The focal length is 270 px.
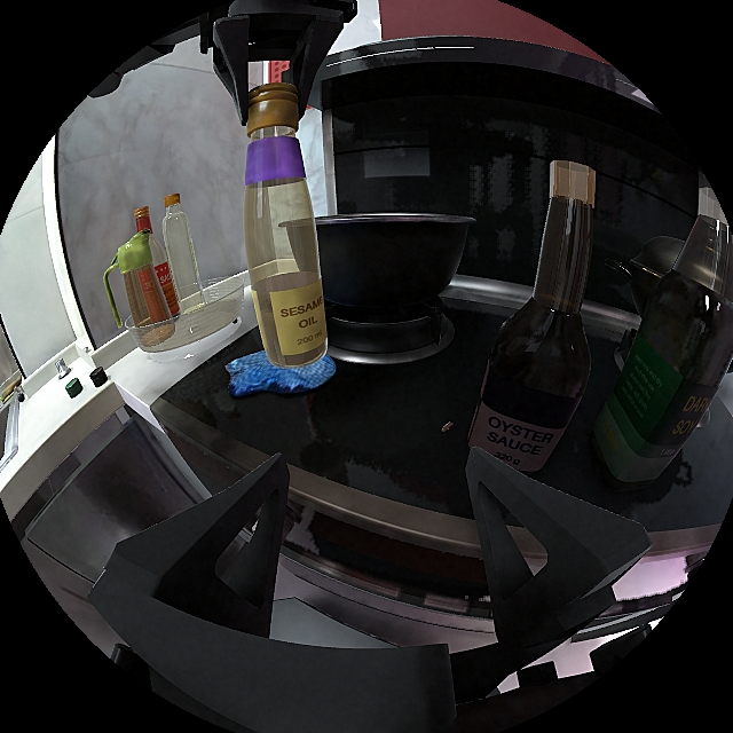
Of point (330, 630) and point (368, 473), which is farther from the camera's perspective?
point (330, 630)

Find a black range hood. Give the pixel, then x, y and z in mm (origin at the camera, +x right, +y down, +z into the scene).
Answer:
(501, 97), at (251, -501, 271)

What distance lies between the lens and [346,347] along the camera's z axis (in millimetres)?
322

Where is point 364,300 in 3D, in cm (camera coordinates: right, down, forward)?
(-0.2, -7.2, 28.7)

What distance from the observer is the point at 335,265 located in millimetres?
258

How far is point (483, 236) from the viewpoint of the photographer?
0.453m

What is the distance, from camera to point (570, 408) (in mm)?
128

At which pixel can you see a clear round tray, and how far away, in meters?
[160,337], 0.305 meters

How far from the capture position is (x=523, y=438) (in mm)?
152

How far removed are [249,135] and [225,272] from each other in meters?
0.581

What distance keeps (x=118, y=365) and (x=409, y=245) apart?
52.4cm

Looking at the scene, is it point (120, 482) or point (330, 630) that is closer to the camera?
point (120, 482)

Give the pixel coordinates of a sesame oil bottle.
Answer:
[275, 252]

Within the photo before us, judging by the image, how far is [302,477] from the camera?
0.608 feet

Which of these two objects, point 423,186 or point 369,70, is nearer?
point 369,70

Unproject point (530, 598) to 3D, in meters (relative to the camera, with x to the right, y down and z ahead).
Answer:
(0.046, 0.064, 0.044)

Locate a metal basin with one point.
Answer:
[400,274]

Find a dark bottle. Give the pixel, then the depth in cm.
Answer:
(633, 415), 12.0 cm

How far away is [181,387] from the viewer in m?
0.282

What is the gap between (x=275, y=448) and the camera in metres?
0.208

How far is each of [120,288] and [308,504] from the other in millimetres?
530

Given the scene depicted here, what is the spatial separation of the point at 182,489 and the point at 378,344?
0.563 metres
